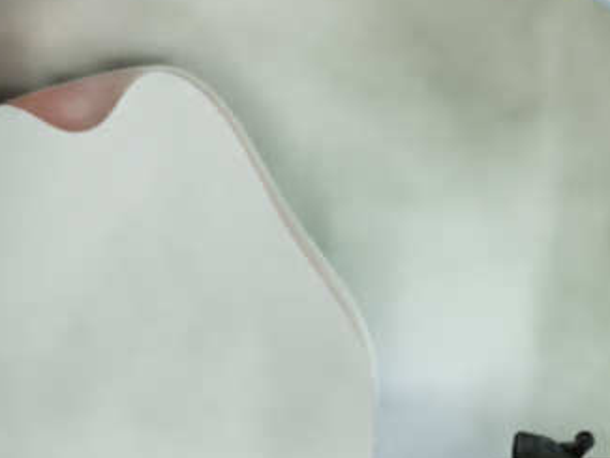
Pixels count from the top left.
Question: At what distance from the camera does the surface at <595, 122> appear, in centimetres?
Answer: 16.9 cm from the camera.

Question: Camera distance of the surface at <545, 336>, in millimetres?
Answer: Maybe 184 mm.

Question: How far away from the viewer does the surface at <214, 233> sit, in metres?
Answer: It's roughly 0.155 m from the lens.

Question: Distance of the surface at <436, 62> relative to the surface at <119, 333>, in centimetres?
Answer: Roughly 4.2 cm in a straight line.

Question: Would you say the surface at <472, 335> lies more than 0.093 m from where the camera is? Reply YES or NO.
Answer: YES

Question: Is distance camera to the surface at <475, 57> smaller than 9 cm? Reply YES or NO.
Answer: NO

